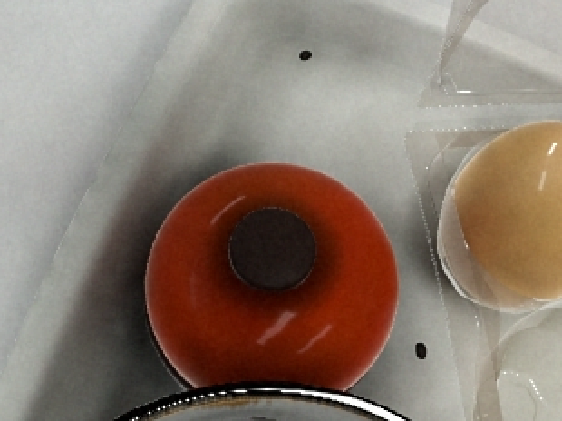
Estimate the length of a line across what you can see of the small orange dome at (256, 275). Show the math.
Actual size: about 6.2 cm
Endpoints: (145, 274), (398, 277)
Size in pixels = sqrt((398 - 145)^2 + (277 - 274)^2) = 253 px
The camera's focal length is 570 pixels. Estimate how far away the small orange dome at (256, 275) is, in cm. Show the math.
Depth = focal length * actual size / size in pixels = 570 * 6.2 / 253 = 14.0 cm
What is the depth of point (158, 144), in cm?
16.0
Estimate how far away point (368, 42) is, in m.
0.19
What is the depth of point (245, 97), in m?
0.19
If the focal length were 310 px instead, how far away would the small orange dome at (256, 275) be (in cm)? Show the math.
Depth = focal length * actual size / size in pixels = 310 * 6.2 / 253 = 7.6 cm
